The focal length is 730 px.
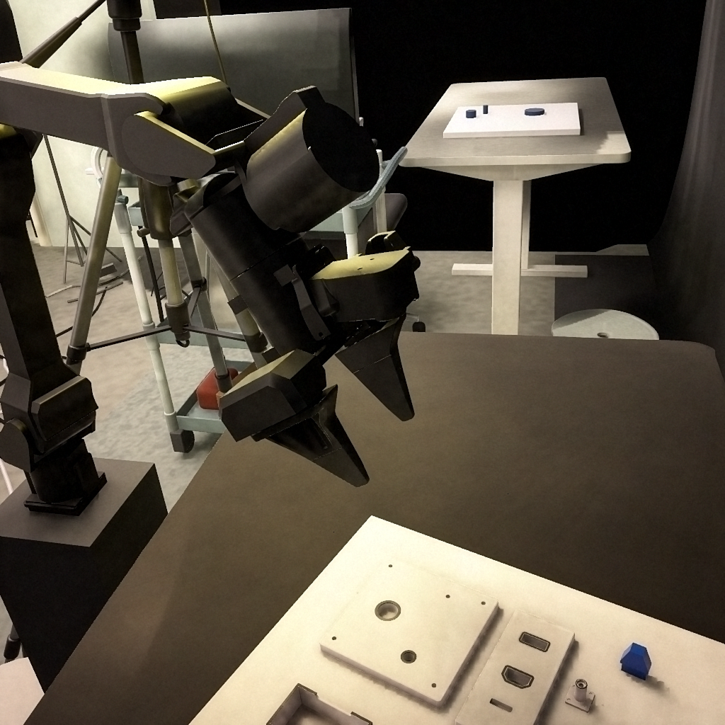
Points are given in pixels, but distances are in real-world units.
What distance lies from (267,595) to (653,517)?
0.376 m

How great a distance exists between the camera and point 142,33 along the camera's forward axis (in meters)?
1.739

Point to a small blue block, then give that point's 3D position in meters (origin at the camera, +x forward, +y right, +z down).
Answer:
(636, 661), at (0.539, 0.204, 0.222)

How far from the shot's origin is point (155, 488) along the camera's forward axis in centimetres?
85.5

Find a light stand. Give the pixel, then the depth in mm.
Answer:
(151, 203), 1058 mm

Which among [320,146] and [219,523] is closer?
[320,146]

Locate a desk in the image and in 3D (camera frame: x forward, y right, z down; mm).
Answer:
(607,132), at (2024, 682, -643)

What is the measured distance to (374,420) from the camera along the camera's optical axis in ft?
2.914

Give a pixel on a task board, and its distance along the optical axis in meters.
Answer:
[493,124], 2.133 meters

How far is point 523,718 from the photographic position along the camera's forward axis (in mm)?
516

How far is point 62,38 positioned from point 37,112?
0.484m

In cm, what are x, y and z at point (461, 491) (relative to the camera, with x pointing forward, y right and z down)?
(76.0, 10.4, 13.5)

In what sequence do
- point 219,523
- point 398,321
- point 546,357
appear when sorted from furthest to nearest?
point 546,357 → point 219,523 → point 398,321

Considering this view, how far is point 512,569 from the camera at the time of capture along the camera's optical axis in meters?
0.652

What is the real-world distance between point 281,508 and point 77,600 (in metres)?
0.247

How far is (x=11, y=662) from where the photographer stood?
1206 mm

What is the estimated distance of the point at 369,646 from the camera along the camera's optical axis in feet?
1.902

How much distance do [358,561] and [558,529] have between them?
0.195 metres

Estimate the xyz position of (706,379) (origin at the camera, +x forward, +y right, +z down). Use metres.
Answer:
(0.913, 0.432, 0.021)

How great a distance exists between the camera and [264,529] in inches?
28.81

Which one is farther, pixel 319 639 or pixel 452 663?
pixel 319 639
